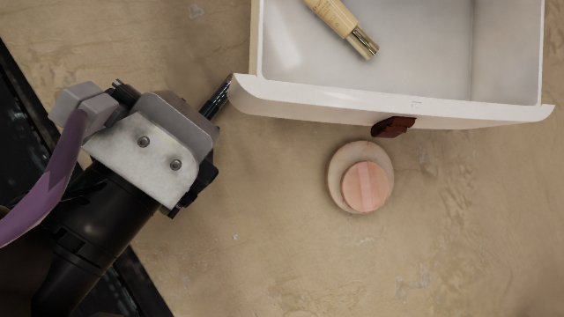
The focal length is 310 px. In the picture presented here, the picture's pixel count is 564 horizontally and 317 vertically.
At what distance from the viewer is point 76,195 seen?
0.569 feet

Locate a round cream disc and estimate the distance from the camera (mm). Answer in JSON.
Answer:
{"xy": [367, 150], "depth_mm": 370}

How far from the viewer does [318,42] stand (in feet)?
0.921

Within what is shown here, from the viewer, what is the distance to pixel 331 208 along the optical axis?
1.230 feet

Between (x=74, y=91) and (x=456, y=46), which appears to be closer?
(x=74, y=91)

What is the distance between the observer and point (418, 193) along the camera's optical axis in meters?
0.403

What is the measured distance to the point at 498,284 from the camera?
0.435 metres

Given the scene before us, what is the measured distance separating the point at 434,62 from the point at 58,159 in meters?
0.327

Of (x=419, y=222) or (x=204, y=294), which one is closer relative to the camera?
(x=204, y=294)

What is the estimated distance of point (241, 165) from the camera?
1.145ft

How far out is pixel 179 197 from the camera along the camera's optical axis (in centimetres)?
15.7

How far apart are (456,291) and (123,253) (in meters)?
0.423

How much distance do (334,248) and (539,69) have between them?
26.7 cm

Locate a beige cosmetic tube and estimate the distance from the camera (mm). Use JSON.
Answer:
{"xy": [346, 19], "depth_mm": 267}

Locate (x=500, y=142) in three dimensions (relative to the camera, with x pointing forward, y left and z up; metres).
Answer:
(0.434, -0.308, 0.023)

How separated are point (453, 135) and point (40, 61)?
1.596 feet

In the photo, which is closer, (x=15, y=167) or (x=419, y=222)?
(x=15, y=167)

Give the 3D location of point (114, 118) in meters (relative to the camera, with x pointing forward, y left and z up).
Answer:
(0.142, 0.077, 0.018)

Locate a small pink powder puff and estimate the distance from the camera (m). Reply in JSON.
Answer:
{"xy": [374, 188], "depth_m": 0.362}

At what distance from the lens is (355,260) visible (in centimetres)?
38.3
